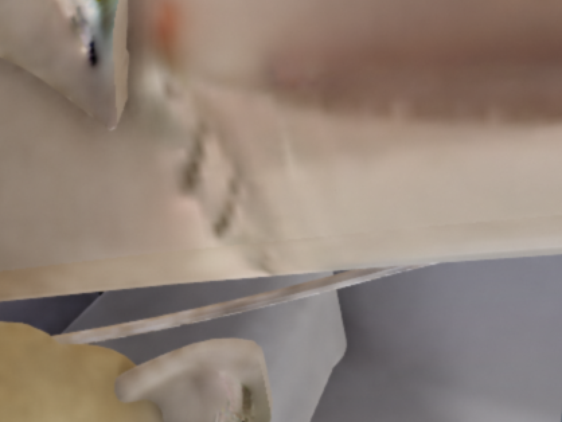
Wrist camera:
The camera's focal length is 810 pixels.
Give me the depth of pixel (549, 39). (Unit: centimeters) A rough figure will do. Around 18 cm
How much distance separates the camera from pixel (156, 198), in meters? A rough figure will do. Around 0.21 m
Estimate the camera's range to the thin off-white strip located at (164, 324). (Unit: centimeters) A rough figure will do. Around 28 cm
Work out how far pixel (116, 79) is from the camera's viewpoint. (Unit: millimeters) Around 187 mm
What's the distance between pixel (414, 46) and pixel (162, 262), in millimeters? Around 89 mm
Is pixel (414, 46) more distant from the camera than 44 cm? No
